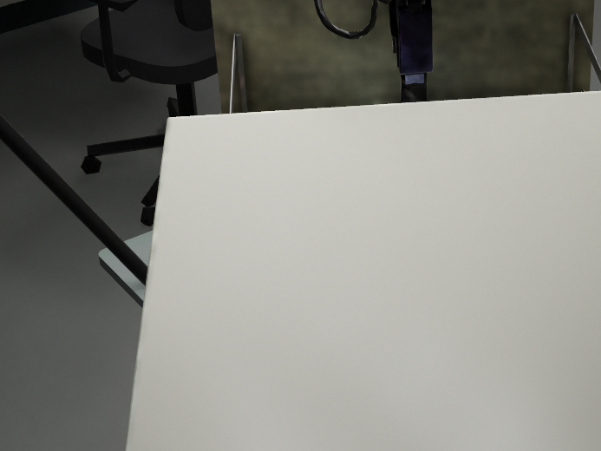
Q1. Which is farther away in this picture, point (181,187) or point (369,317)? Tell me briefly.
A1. Of point (181,187) and point (369,317), the one farther from the camera is point (181,187).

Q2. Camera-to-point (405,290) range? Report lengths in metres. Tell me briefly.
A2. Along the camera's viewing axis, point (405,290) is 0.807 m out.

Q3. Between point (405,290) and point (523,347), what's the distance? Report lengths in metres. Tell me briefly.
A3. A straight line from point (405,290) to point (523,347) would be 0.083 m long.

